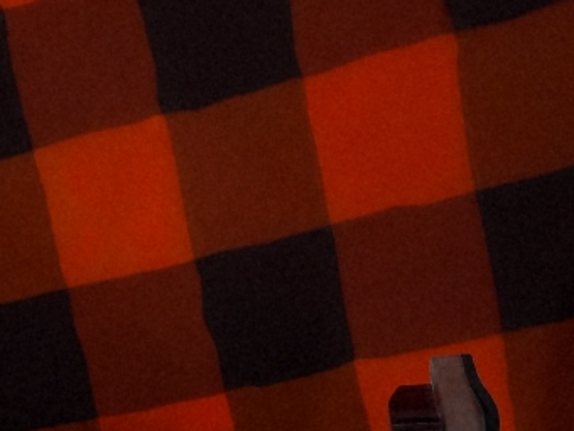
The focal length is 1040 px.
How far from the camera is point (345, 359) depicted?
0.943 ft

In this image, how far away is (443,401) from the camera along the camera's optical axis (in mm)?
145

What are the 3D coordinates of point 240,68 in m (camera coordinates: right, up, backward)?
(-0.012, 0.039, -0.277)

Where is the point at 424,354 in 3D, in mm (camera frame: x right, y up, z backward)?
(38, -38, -282)

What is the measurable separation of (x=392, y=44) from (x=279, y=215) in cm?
5.5

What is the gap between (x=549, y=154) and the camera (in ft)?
0.86

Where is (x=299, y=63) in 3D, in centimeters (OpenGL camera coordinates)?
(0.3, 4.0, -27.2)

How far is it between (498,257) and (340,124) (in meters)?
0.06

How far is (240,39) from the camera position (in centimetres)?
27.5

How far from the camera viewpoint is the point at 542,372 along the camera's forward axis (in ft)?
0.90

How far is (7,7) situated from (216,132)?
0.07m

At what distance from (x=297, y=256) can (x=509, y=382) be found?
2.63 inches

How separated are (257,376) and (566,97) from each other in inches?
4.54

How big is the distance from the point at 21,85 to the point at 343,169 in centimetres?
9.3

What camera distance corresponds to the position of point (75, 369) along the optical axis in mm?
310

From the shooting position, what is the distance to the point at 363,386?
288 millimetres

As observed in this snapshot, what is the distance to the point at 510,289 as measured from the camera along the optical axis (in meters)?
0.27

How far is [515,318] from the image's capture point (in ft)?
0.90
